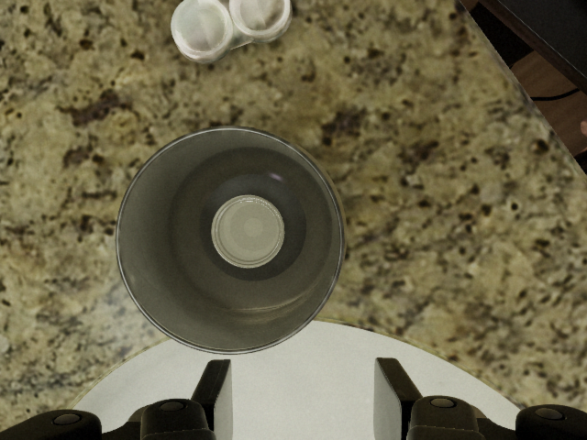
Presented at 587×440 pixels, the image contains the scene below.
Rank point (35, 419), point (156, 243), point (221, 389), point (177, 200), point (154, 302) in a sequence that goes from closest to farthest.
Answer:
point (35, 419) < point (221, 389) < point (154, 302) < point (156, 243) < point (177, 200)

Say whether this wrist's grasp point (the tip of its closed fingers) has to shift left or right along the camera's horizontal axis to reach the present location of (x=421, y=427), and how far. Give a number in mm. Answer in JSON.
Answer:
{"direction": "right", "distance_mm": 17}

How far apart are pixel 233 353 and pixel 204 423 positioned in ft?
0.291

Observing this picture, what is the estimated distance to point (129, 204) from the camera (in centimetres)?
19.4

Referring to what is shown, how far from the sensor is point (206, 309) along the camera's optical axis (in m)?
0.249

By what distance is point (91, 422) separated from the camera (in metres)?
0.102

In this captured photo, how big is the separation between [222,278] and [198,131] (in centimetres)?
11.3

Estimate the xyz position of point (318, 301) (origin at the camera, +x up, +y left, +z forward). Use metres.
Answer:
(-0.029, -0.009, 0.197)

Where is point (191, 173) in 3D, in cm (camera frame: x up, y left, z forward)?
(2.2, 4.9, 26.8)

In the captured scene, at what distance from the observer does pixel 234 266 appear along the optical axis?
0.942ft

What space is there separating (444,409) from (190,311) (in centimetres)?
14.4

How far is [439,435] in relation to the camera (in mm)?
84

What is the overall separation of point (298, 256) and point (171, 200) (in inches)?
2.75

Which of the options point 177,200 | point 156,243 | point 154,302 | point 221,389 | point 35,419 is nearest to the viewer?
point 35,419

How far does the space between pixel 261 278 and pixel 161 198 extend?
2.82 inches

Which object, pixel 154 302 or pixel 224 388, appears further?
pixel 154 302

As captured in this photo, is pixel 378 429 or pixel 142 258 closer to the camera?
pixel 378 429

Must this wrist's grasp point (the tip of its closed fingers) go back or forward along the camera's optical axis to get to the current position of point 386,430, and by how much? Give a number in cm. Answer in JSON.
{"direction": "back", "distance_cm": 2.3}

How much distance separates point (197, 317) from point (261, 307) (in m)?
0.050

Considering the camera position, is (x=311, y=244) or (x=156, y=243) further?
(x=311, y=244)

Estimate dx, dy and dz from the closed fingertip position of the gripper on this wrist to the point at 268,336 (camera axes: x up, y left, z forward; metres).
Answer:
(0.006, 0.012, 0.046)

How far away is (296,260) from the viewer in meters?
0.284

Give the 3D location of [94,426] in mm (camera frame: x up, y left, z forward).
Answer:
(-38, 36, 102)

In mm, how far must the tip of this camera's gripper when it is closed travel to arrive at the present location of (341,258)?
50

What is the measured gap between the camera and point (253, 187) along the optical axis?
28.6cm

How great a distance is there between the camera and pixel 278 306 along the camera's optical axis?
10.51 inches

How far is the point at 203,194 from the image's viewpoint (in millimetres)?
282
